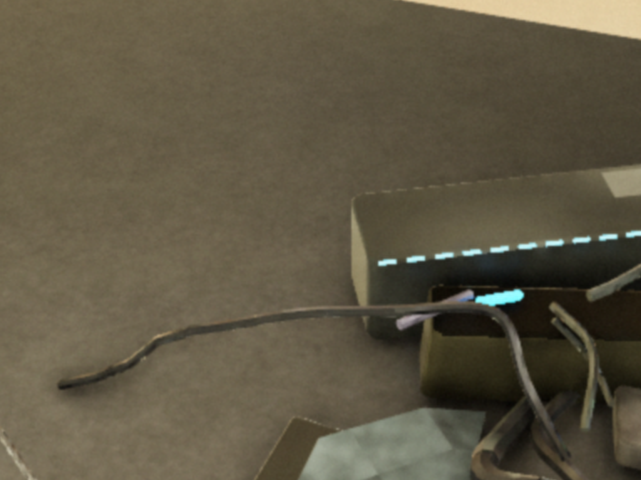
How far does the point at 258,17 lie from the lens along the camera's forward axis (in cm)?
104.1

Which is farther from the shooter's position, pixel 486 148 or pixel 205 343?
pixel 486 148

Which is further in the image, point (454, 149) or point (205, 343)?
point (454, 149)

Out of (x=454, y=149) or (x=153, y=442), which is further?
(x=454, y=149)

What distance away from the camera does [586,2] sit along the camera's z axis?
2.322m

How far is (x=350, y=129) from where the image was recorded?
2.983 feet

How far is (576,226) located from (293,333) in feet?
0.584

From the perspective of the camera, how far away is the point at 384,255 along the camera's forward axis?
69.8 cm

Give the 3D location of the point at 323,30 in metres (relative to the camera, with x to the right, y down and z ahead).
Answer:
(0.003, -0.171, 1.023)

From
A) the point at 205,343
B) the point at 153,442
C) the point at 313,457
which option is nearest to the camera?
the point at 313,457

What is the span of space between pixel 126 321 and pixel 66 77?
0.288m

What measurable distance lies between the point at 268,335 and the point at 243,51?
1.090ft

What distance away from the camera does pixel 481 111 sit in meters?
0.926

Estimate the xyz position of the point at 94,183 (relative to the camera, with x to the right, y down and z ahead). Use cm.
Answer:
(-15.3, -3.9, 86.3)

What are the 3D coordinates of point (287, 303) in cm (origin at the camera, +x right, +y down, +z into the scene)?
(-2.0, 3.9, 76.2)

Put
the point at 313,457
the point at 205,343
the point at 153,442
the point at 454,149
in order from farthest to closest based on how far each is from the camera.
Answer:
1. the point at 454,149
2. the point at 205,343
3. the point at 153,442
4. the point at 313,457

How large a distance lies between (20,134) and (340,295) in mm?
288

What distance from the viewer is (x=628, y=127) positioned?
0.905 meters

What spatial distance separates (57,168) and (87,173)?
0.073ft

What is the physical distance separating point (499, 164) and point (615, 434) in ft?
0.886

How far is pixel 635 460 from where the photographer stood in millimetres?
638

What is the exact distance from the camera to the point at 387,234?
0.712m

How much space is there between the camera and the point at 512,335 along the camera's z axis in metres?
0.634
